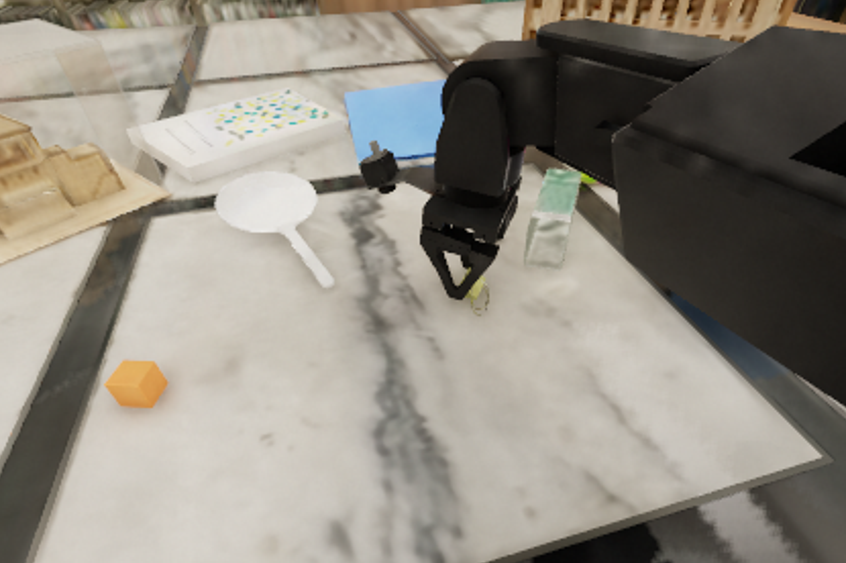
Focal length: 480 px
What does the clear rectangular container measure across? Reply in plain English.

The clear rectangular container: about 42 millimetres.

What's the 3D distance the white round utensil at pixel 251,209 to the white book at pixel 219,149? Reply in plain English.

They're about 178 millimetres apart.

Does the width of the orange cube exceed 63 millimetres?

no

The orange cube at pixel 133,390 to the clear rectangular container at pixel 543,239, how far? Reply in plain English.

Looks like 388 millimetres.

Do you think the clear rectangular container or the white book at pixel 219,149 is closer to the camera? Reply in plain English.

Closer: the clear rectangular container

